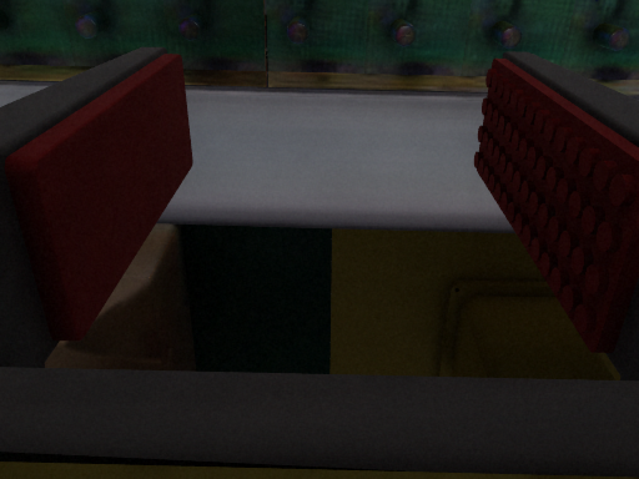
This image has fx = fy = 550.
[request] how far should the hand go to the side and up or down to be in front of point (326, 116)
[reply] It needs 0.2 cm left and 2.1 cm down.
[request] how far should the hand go to the side and up or down to be in front of point (338, 180)
[reply] It needs 0.2 cm right and 4.3 cm down.
[request] how far should the hand go to the side and up or down to be in front of point (467, 198)
[reply] It needs 4.7 cm right and 5.0 cm down.
[request] How far forward of the tool tip is point (467, 198), along the tool axis?
[reply] 7.2 cm forward.
[request] How far in front of the tool tip does point (326, 116) sit along the gripper's pointing direction, ignoring sideways offset?
[reply] 7.0 cm in the pointing direction.
